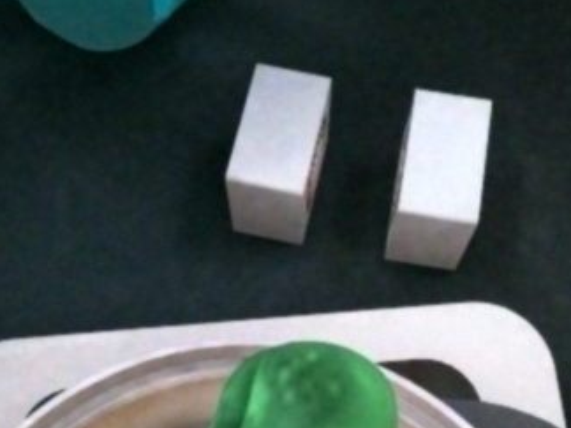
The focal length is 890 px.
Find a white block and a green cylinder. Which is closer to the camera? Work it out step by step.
White block: pixel (268, 127), depth: about 23.7 cm
Green cylinder: pixel (316, 420), depth: about 10.6 cm
Comparison: 10.6 < 23.7
Closer to the camera: green cylinder
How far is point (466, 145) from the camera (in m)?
0.237
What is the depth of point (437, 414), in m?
0.162
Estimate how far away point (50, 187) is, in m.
0.272
